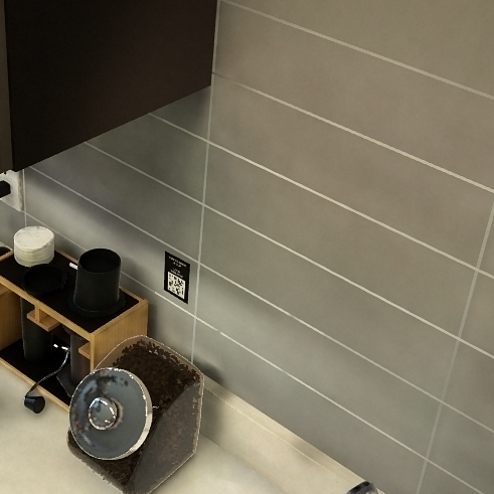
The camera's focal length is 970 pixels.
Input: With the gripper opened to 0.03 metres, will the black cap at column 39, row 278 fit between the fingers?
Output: No.
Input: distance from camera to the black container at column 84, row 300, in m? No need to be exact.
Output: 1.5 metres.
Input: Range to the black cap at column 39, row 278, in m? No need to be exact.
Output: 1.6 metres.
